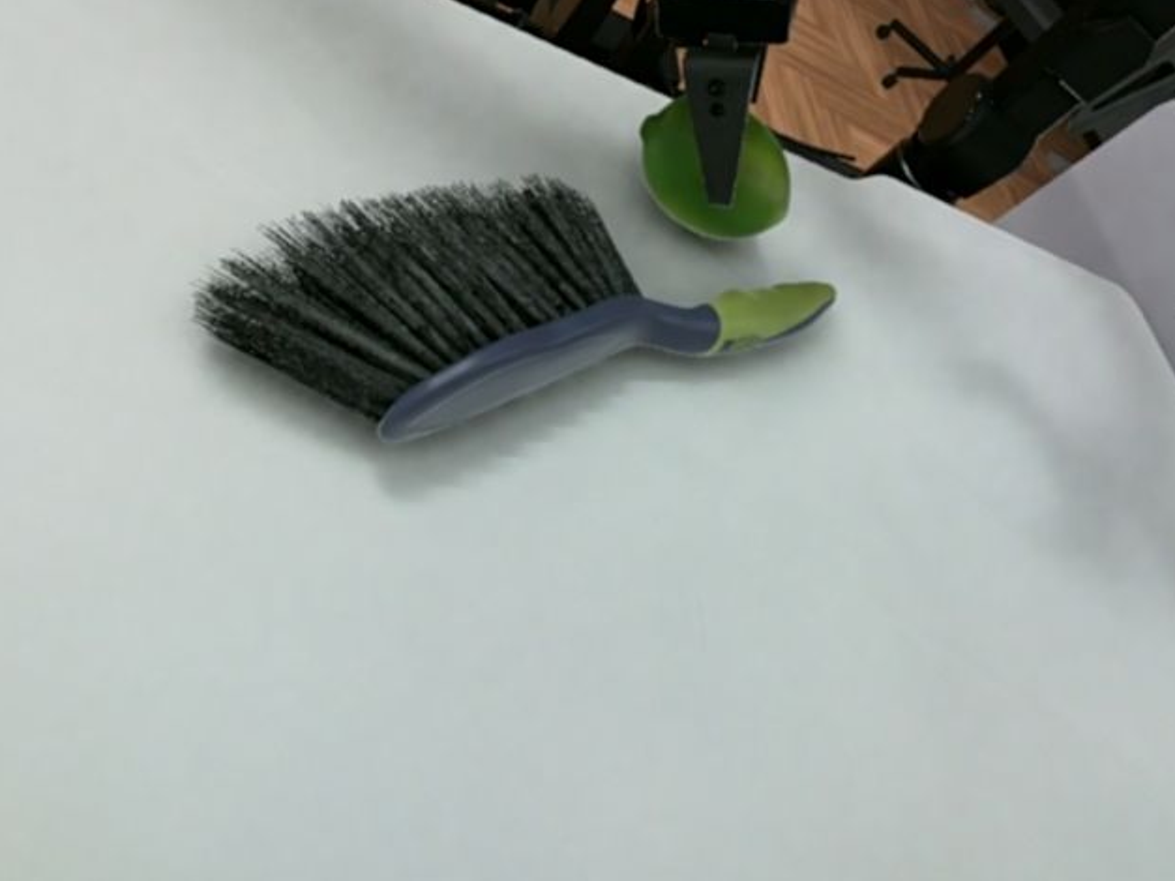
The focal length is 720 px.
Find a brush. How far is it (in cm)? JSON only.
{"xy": [456, 340], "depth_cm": 22.5}
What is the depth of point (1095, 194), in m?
0.85
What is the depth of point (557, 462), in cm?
27.3
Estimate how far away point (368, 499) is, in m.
0.23
